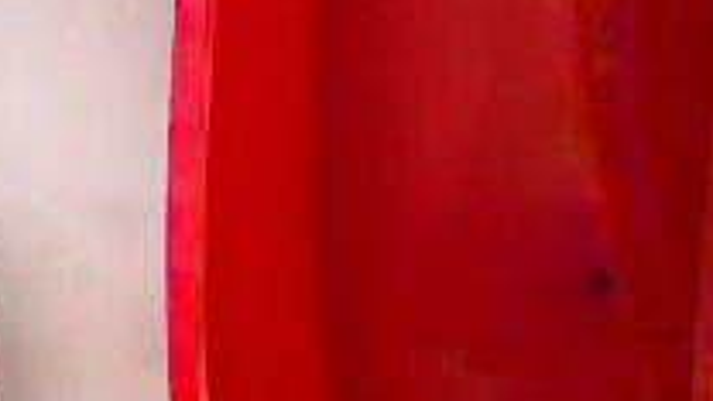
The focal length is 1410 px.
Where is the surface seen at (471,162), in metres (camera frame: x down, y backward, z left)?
(-0.003, -0.111, -0.009)

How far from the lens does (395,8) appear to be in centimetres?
10.9

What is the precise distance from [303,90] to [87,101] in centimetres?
2.1

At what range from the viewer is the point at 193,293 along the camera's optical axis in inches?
2.87

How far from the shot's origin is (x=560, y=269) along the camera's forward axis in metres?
0.113

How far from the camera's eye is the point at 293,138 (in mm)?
102

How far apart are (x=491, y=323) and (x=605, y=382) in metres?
0.011

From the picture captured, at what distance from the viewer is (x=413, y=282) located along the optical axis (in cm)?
11.4

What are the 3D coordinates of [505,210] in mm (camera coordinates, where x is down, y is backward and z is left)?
(1, -112, -12)

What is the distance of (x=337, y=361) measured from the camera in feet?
0.383

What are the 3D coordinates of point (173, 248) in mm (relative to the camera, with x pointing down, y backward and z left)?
(2, -72, 9)

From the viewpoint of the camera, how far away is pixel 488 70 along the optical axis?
110mm

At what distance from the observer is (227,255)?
79mm

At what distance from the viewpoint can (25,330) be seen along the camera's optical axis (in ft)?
0.400
